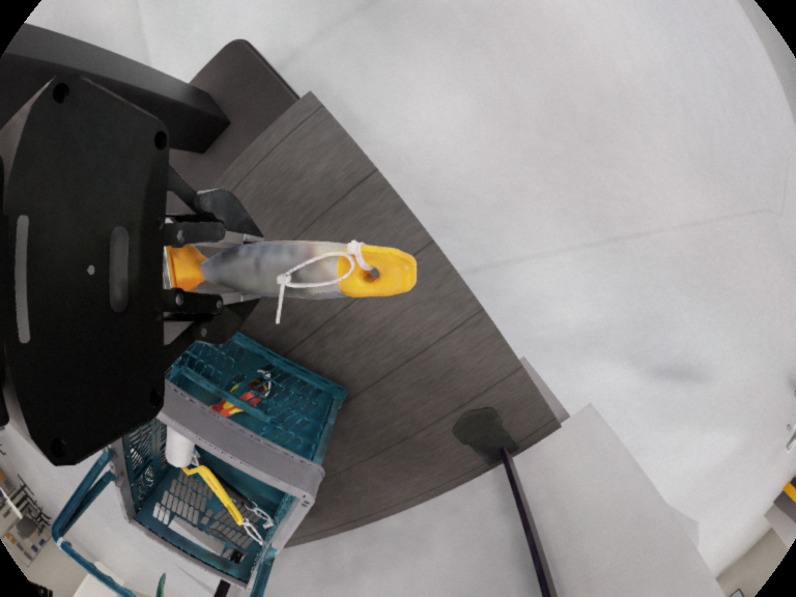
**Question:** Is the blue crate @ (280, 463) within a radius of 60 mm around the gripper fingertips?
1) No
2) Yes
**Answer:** 1) No

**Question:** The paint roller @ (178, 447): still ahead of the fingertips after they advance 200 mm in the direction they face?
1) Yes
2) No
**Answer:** 2) No

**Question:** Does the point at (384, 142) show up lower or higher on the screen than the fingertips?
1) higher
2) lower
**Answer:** 1) higher

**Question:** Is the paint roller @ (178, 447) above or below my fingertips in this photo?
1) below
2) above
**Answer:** 1) below

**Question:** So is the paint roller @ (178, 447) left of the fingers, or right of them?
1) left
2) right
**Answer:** 1) left

